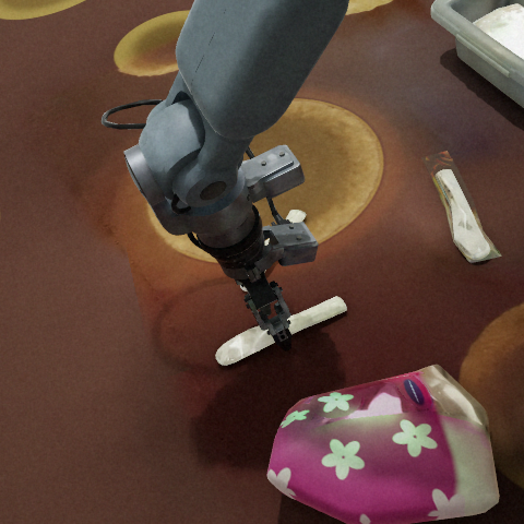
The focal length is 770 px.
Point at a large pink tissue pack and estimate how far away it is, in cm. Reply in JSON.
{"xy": [359, 472], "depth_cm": 71.4}
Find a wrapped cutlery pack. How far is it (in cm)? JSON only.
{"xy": [457, 201], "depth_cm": 99.3}
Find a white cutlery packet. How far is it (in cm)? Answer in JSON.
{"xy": [245, 344], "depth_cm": 92.6}
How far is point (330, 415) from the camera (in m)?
0.761
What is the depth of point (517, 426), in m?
0.788
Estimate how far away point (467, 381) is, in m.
0.837
